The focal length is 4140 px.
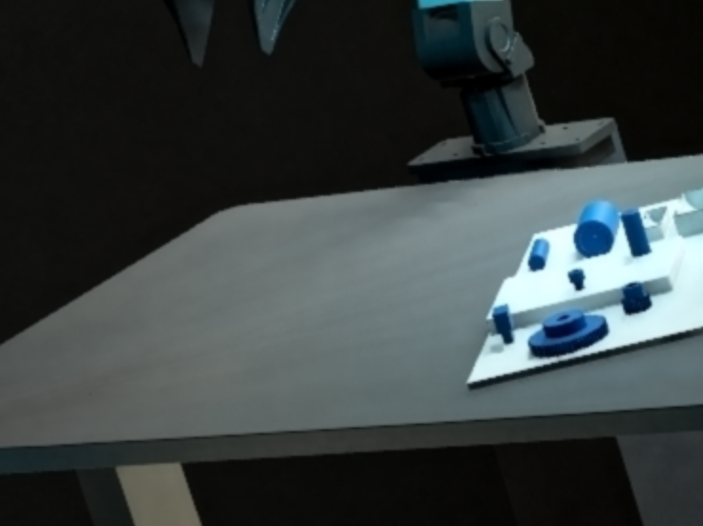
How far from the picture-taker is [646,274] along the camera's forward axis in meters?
3.228

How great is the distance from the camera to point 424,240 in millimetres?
3624

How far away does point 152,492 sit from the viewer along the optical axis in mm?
3736

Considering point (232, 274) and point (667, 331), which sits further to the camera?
point (232, 274)

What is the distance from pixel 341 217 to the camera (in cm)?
379.8

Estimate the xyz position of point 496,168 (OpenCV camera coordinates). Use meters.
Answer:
(0.133, -0.087, 3.774)

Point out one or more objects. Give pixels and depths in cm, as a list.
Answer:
- large blue gear (570, 323): 314.4 cm
- large blue cylinder (591, 221): 335.9 cm

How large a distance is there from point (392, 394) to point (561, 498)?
659 mm

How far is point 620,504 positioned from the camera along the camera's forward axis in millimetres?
3791

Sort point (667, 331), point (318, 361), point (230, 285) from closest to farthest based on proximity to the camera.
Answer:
point (667, 331)
point (318, 361)
point (230, 285)

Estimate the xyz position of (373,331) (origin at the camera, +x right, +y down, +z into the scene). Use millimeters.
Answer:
(18, 56, 3390)

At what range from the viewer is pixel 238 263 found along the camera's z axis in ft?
12.308

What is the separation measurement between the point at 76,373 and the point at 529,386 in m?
0.578

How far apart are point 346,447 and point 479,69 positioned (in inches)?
25.38

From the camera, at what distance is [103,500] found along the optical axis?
3726 millimetres

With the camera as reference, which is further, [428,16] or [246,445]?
[428,16]

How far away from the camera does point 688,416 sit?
2.966m

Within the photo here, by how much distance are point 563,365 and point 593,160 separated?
2.100 feet
